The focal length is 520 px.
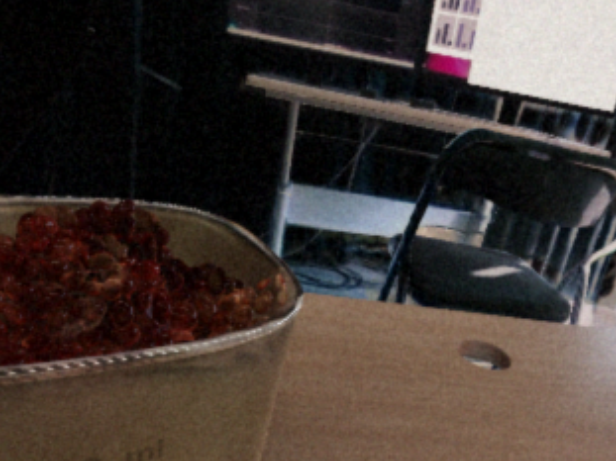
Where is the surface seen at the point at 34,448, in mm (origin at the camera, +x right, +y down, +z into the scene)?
(-71, 57, 141)

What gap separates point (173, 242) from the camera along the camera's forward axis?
275 millimetres

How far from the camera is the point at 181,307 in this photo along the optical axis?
0.634 feet

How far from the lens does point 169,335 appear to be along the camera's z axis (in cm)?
18.1

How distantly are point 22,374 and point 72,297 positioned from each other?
46mm

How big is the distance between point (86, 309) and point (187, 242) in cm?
10.5

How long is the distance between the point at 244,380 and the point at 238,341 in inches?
0.80

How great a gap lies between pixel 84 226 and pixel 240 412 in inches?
3.42

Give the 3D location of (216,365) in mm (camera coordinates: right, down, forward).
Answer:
(-29, 42, 160)

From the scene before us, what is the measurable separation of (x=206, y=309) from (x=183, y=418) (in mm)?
45

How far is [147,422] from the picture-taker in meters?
0.154

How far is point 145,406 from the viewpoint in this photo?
15.2 centimetres

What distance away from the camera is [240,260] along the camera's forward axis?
24.9 centimetres

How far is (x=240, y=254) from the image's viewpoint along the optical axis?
0.820ft

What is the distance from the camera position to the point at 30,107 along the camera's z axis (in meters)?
0.165

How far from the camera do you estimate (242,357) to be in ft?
0.542

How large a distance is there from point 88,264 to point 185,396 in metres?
0.055

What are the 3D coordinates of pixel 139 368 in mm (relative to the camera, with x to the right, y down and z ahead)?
(-46, 38, 146)
